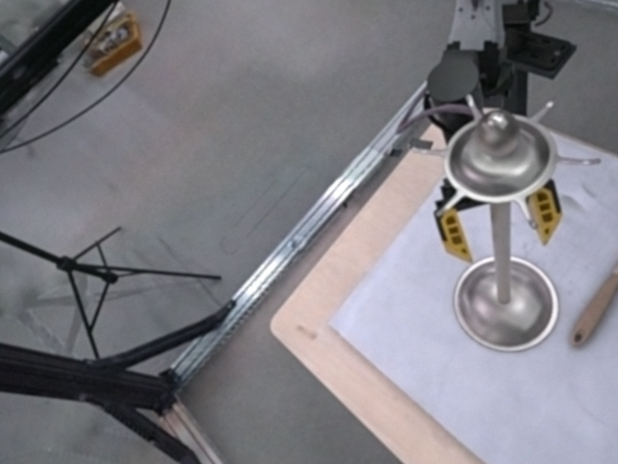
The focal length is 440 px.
Find out if the light stand at <68, 268> is farther than 3 metres from the camera
Write 1 for yes and 0 for no.
Answer:
0
Need to know the nearer one: the spot at <228, 141> or the silver metal utensil stand at <526, 156>.
Answer:
The silver metal utensil stand at <526, 156>.
How much distance separates the camera from the spot at <265, 97>?
Answer:
2.05 metres.
How far is the silver metal utensil stand at <526, 156> located from the light stand at <68, 268>?
Answer:
1.47 metres.
How far off is the spot at <216, 401> from whoever took this picture?
Answer:
1.49 metres.
what is the distance from camera to the spot at <420, 36> minus the distance to the spot at <320, 412>
Answer:
0.50 metres.
Of the spot at <226, 345> and the spot at <71, 8>, is the latter farther from the camera? Write 1 for yes and 0 for no.
Answer:
0
